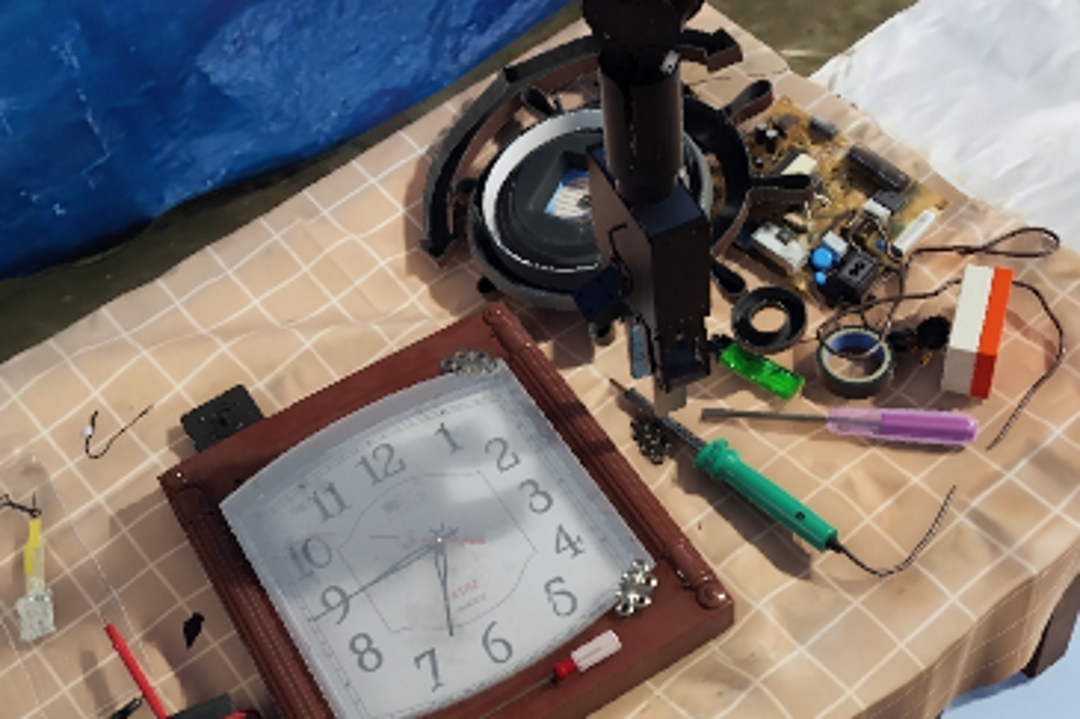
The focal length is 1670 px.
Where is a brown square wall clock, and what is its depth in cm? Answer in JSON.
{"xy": [510, 539], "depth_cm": 116.5}
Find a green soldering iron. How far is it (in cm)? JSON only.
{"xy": [758, 489], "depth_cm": 118.0}
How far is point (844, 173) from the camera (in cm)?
136.3
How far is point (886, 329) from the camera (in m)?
1.256
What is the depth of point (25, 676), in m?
1.188
